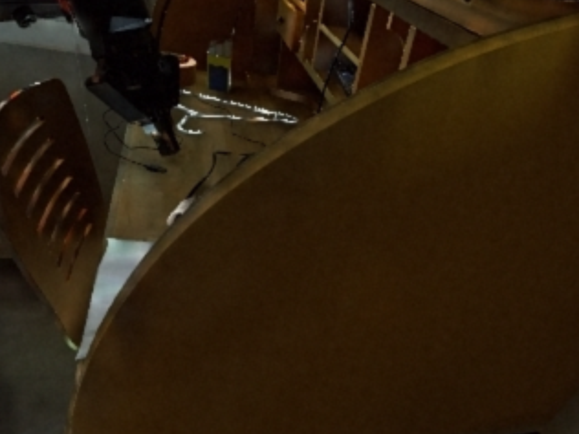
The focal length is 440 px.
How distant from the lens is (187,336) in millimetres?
276

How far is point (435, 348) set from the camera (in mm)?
333

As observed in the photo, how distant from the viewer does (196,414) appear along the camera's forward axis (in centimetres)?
32.2

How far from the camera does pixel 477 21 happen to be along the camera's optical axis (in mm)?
324

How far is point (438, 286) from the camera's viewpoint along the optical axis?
0.963 feet

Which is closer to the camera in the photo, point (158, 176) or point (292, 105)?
point (158, 176)

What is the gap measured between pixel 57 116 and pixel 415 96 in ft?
3.011

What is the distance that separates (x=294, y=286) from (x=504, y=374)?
24.9 cm

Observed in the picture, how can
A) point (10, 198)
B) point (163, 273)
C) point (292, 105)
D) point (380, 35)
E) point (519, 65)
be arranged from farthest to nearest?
point (292, 105)
point (10, 198)
point (380, 35)
point (163, 273)
point (519, 65)

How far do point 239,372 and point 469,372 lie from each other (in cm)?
20.9

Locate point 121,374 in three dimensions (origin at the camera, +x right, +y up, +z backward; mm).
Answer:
(-108, -105, -285)

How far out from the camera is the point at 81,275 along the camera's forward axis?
3.169 feet

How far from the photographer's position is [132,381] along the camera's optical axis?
290mm

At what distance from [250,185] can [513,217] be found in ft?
0.555

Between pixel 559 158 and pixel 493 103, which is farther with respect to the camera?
pixel 559 158

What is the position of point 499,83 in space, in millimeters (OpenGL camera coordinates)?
(105, 64, -223)

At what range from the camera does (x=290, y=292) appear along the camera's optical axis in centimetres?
27.1
